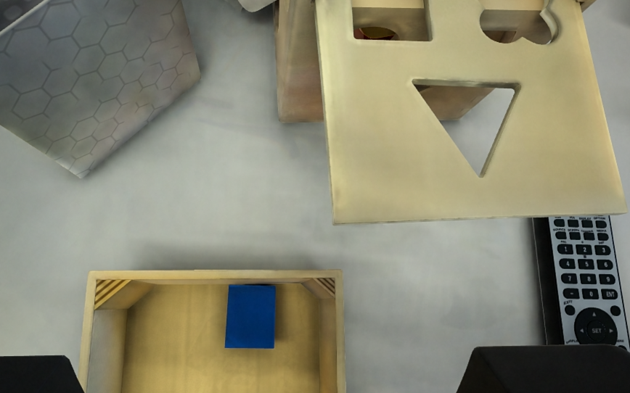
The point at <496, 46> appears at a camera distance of 0.186 m.
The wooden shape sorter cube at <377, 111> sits 0.170 m from the camera.
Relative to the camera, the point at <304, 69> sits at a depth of 0.234 m.
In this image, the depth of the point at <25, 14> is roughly 0.156 m.
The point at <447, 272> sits 0.293 m from the camera.
